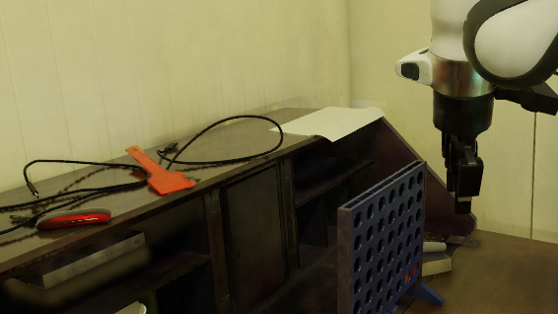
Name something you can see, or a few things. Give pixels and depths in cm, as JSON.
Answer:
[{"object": "blue rack", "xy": [366, 249], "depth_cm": 76.7}, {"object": "white paper sheet", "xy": [335, 119], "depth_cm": 127.0}, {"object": "black cable", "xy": [106, 164], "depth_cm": 100.4}, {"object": "cabinet door", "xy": [249, 258], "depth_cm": 97.6}, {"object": "orange spatula", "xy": [162, 178], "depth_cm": 86.7}]

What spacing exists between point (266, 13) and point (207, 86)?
0.293 m

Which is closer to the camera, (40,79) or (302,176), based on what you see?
(40,79)

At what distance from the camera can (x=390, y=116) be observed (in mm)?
1825

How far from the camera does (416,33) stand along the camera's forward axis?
1.716m

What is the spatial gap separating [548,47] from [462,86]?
16.0 cm

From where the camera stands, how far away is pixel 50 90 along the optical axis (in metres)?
0.971

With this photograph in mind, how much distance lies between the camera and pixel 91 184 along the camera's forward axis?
0.897m

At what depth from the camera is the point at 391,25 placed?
1.752 meters

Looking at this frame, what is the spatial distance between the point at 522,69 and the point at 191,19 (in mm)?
841

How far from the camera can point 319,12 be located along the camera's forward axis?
1676 mm

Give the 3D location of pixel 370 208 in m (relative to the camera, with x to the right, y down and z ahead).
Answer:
(0.125, 0.071, 0.782)

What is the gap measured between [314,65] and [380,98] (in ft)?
0.918

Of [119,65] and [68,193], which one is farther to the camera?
[119,65]

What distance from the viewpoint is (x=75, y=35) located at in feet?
3.290

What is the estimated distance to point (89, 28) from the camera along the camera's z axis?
3.363 ft

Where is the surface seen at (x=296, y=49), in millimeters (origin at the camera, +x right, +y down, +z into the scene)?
(48, -294, 1586)

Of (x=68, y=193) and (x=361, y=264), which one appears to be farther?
(x=68, y=193)
